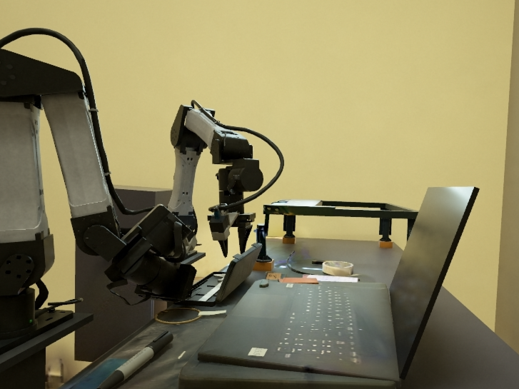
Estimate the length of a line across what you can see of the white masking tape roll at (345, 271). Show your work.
Actual size ≈ 8.6 cm
Edge pixels: (322, 268), (353, 268)
Size in the image = 353 − 322 = 31 px
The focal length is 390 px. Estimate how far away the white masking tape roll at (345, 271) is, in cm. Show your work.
Distance = focal length × actual size ÷ size in the image = 390 × 8.6 ÷ 31 = 108.2 cm
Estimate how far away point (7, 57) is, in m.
0.52
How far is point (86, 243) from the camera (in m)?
0.57
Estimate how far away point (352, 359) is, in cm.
48.3
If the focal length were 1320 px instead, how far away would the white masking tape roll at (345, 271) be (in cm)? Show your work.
Distance = focal length × actual size ÷ size in the image = 1320 × 8.6 ÷ 31 = 366.2 cm
